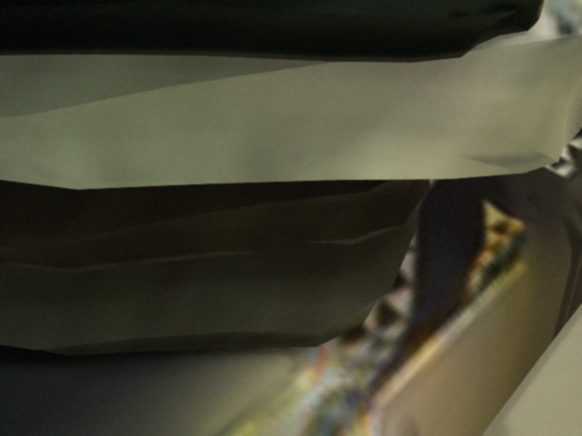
Is the surface at (441, 133) further back in the scene than the surface at (42, 237)? nope
What's the range from the camera to the surface at (301, 84)? A rough figure will do. The camera is 14 cm from the surface at (301, 84).
Estimate depth: the surface at (436, 4). A rough figure will do. Depth: 10 cm.
Would you say the surface at (127, 68) sits under 20 cm away from the camera? yep
the camera and the surface at (83, 330) less than 10 cm apart? nope
Estimate the camera's range to the surface at (307, 200). A rough figure will do. Maybe 19 cm.
